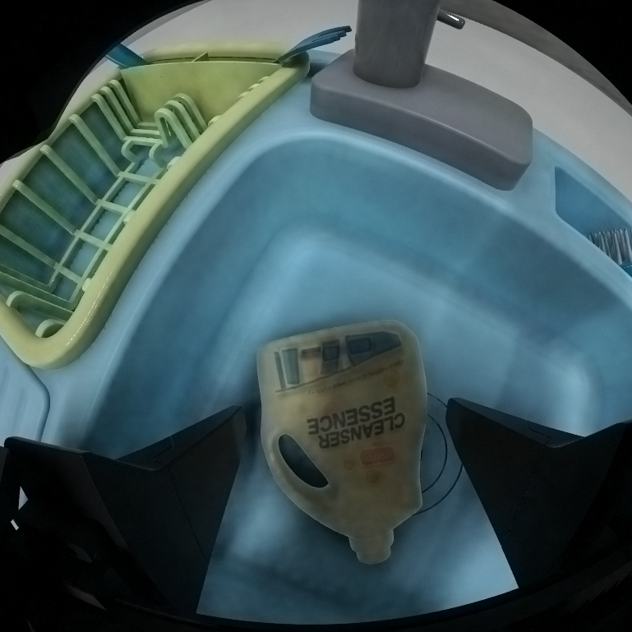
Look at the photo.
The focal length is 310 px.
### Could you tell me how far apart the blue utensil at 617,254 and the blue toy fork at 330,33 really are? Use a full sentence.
Between the blue utensil at 617,254 and the blue toy fork at 330,33, the distance is 6.1 in.

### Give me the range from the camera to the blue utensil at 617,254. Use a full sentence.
The blue utensil at 617,254 lies at roughly 3.4 in from the camera.

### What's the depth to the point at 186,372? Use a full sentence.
The point at 186,372 has a depth from the camera of 4.4 in.

